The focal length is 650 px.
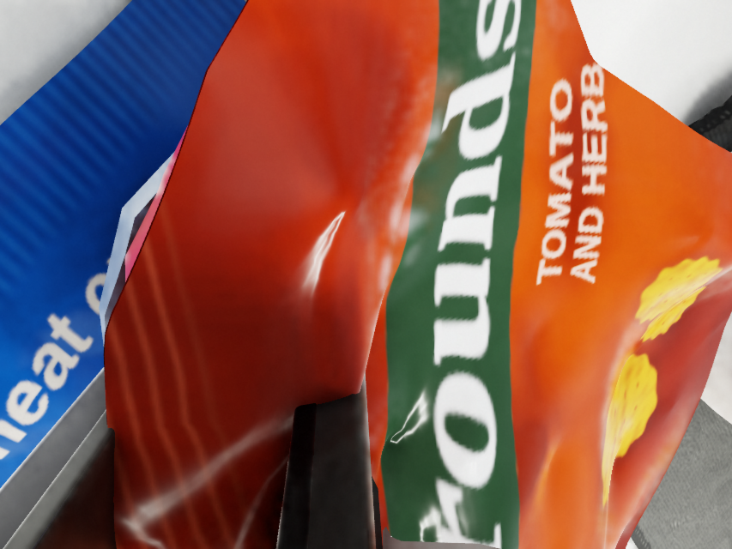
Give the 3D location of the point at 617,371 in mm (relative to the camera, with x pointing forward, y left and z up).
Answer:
(122, -47, -18)

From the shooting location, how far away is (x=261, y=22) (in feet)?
0.198

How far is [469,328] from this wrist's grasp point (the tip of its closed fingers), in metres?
0.038

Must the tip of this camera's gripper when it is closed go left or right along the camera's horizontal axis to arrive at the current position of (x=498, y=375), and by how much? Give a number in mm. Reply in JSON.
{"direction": "right", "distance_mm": 34}

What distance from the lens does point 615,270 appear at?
0.348 ft

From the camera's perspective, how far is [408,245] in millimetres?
84

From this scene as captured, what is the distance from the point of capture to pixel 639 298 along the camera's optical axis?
0.111 meters

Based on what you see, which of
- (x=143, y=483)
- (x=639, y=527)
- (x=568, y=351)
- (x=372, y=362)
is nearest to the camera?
(x=143, y=483)

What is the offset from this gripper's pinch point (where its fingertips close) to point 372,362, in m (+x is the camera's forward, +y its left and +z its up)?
(0.012, -0.015, 0.008)

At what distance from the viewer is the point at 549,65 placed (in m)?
0.096

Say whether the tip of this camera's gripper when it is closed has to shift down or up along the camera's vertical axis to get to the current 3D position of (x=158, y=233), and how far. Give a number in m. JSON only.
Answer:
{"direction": "up", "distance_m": 0.023}

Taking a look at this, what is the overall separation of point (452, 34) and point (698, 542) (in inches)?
12.91

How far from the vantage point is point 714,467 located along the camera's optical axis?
0.310 meters

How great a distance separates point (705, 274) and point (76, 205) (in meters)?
0.115

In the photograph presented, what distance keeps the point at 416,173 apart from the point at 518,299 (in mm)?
30

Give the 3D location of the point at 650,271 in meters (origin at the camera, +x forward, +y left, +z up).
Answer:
(0.108, -0.047, 0.000)

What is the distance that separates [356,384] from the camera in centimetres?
6.1

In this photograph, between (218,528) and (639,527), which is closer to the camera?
(218,528)

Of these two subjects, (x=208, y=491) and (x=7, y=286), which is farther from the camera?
(x=7, y=286)

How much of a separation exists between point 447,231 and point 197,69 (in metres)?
0.075

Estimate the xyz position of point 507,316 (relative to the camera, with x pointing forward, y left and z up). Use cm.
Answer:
(9.8, -2.1, -0.6)

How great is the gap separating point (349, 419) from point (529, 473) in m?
0.053

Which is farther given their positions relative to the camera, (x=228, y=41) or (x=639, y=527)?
(x=639, y=527)

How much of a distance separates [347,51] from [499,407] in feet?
0.188

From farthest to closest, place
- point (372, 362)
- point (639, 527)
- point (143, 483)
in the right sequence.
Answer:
1. point (639, 527)
2. point (372, 362)
3. point (143, 483)

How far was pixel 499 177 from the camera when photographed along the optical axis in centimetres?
9.3

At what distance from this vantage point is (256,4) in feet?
0.198
